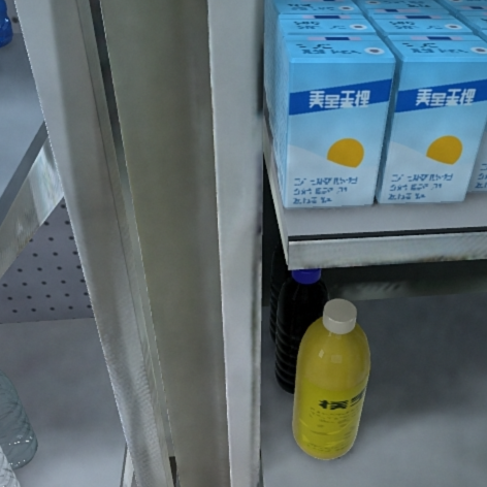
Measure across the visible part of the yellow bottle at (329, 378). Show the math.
Real size ~ 7.3 cm
Edge pixels: (296, 375), (367, 383)
Size in the image = sqrt((367 - 296)**2 + (383 - 375)**2) = 71 px
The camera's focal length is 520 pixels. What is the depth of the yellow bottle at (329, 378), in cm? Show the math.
Depth = focal length * real size / size in the image = 520 * 7.3 / 71 = 53.5 cm
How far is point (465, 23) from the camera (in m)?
0.304
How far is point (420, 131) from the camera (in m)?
0.269
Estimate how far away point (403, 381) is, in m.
0.683
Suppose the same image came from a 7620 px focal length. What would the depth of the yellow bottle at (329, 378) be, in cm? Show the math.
Depth = focal length * real size / size in the image = 7620 * 7.3 / 71 = 783.5 cm
